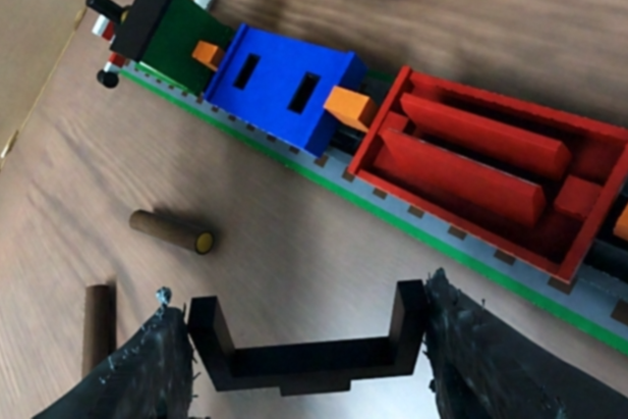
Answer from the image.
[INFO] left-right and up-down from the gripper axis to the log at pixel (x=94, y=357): left by 15.8 centimetres, down by 19.0 centimetres
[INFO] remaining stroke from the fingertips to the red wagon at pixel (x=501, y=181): 4.7 centimetres
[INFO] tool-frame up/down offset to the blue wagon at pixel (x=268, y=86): up by 1.5 centimetres
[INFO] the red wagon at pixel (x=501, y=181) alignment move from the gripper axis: right by 6.6 centimetres, up by 1.2 centimetres
